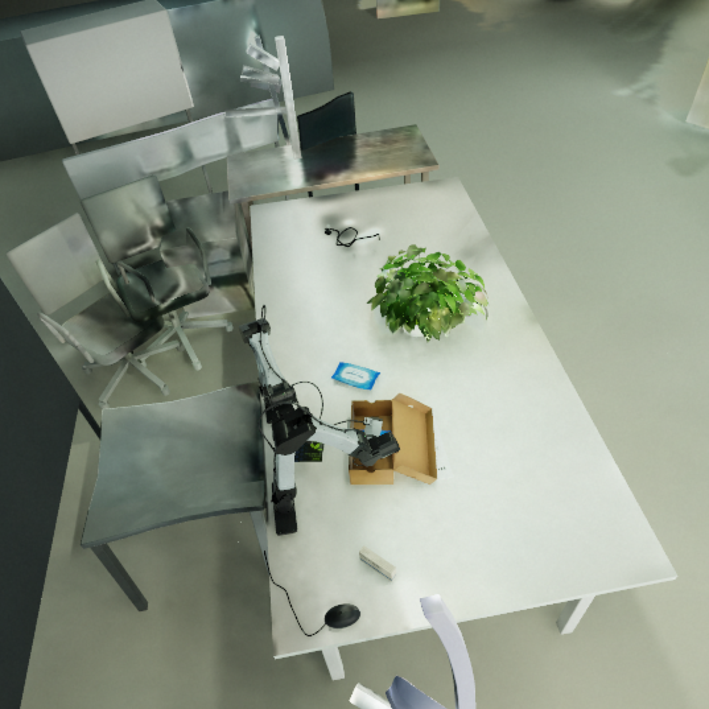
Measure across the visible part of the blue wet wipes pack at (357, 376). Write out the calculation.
Actual span ≈ 16.4 cm
Edges: (336, 369), (374, 382)
Span in the image = √((374 - 336)² + (382 - 369)²) = 40 px
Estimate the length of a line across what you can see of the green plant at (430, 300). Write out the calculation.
Actual span ≈ 34.3 cm
Edges: (417, 336), (447, 255)
Span in the image = √((447 - 417)² + (336 - 255)²) = 86 px
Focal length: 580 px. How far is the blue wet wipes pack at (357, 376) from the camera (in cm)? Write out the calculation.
Distance = focal length × actual span / span in the image = 580 × 16.4 / 40 = 237.8 cm
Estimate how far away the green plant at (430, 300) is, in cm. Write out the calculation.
Distance = focal length × actual span / span in the image = 580 × 34.3 / 86 = 231.3 cm
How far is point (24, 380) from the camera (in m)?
1.926
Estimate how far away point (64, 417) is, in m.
2.170
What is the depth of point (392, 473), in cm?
189.4
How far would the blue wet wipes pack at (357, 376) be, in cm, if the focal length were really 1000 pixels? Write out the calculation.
Distance = focal length × actual span / span in the image = 1000 × 16.4 / 40 = 410.0 cm
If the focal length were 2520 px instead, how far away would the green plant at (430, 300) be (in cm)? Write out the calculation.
Distance = focal length × actual span / span in the image = 2520 × 34.3 / 86 = 1005.1 cm
